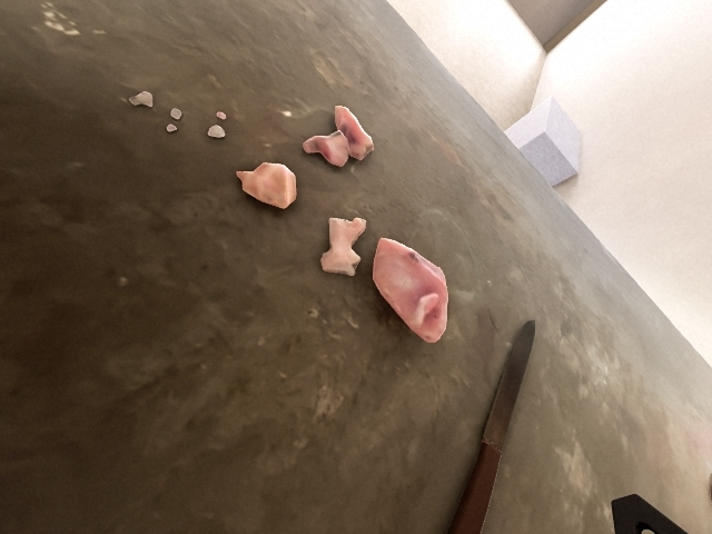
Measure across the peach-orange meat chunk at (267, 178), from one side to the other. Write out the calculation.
Actual size ≈ 3.5 cm
Opposite edges: (260, 201), (273, 163)
Apparent size = √((273 − 260)² + (201 − 163)²) = 40 px
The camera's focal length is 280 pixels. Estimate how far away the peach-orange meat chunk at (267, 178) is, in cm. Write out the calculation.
Depth = focal length × actual size / apparent size = 280 × 3.5 / 40 = 24.5 cm
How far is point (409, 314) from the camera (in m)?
0.222
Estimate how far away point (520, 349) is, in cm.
34.0
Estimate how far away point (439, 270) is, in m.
0.257
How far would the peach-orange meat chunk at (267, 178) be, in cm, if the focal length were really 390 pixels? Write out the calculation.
Depth = focal length × actual size / apparent size = 390 × 3.5 / 40 = 34.1 cm
